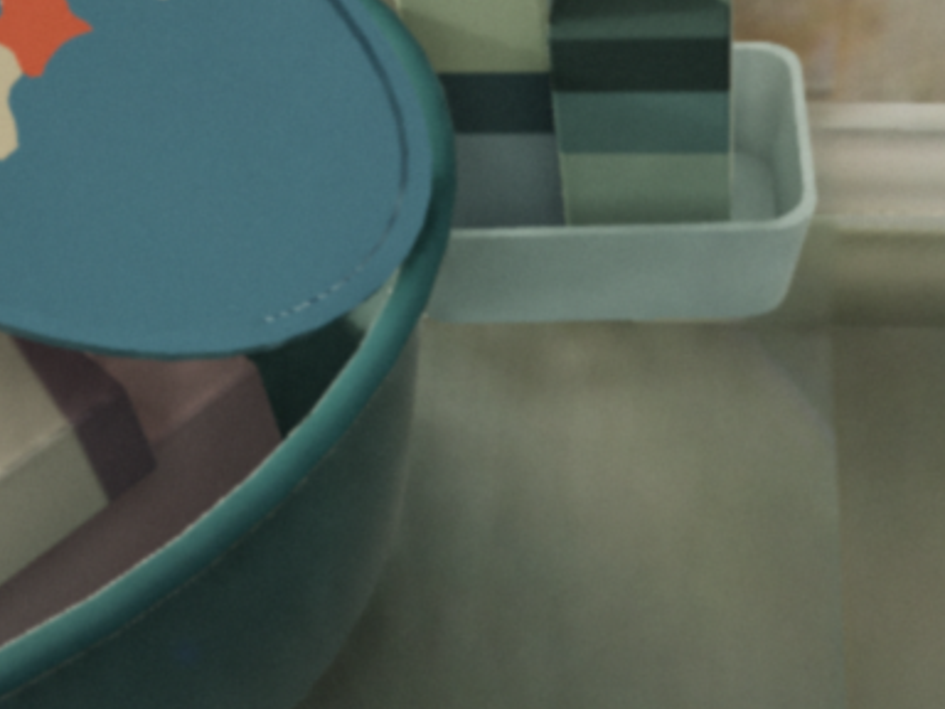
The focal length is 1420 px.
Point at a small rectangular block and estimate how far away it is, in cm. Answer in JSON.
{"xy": [13, 434], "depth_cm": 27.2}
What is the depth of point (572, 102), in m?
0.341
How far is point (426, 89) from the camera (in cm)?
30.4
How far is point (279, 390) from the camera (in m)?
0.371
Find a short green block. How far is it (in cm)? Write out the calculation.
Location: (601, 40)
Edge pixels: (548, 67), (733, 67)
Size in the image = 733 - 548 = 185 px
Actual size ~ 4.3 cm
Distance from the camera = focal length * actual size / size in the image = 1420 * 4.3 / 185 = 33.0 cm
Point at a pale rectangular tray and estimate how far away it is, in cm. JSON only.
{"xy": [510, 264], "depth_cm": 36.8}
